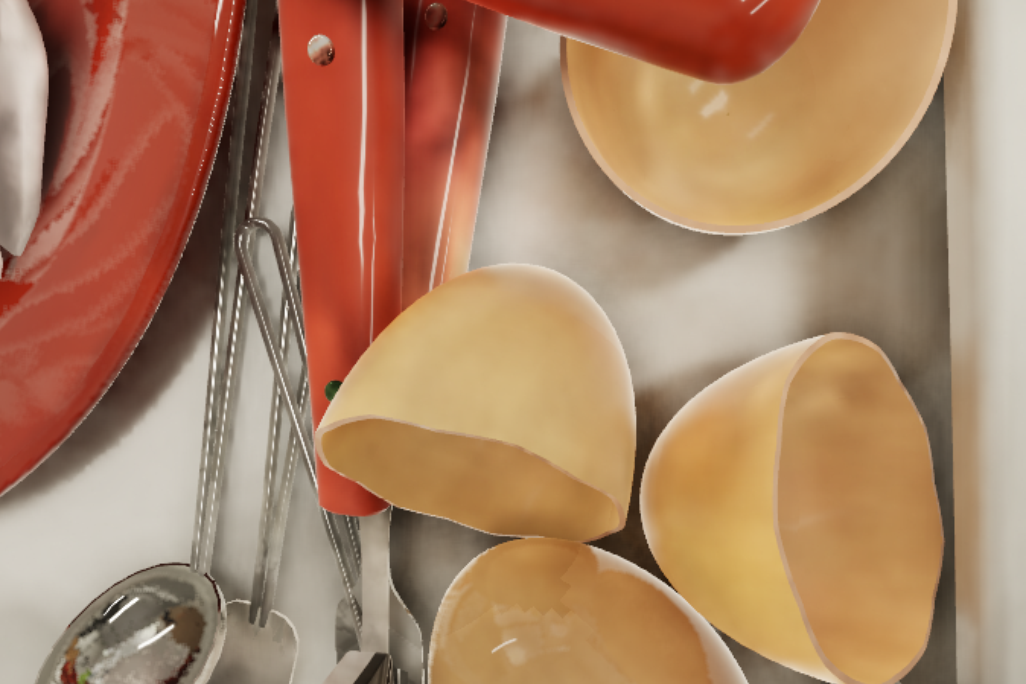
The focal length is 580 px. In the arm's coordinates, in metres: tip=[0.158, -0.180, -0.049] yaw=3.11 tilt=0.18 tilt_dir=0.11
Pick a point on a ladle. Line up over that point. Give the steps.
Ladle: at (114, 680)
Where the gripper would land: (612, 633)
Error right in the image: about -0.104 m
Error up in the image: about -0.015 m
Image right, in the arm's axes = (cos(yaw), sin(yaw)) = (cos(3.11), sin(3.11)) = (-1.000, 0.032)
Image up, in the arm's axes = (-sin(yaw), cos(yaw)) = (-0.032, -1.000)
Move = error right * image right + error up * image up = -0.104 * (-1.000, 0.032) + (-0.015) * (-0.032, -1.000) = (0.104, 0.012) m
Target = tip + move = (0.158, -0.180) + (0.104, 0.012) = (0.262, -0.168) m
Length of the move = sqrt(0.104^2 + 0.012^2) = 0.105 m
Lined up already (within 0.02 m)? 0.105 >= 0.02, so no
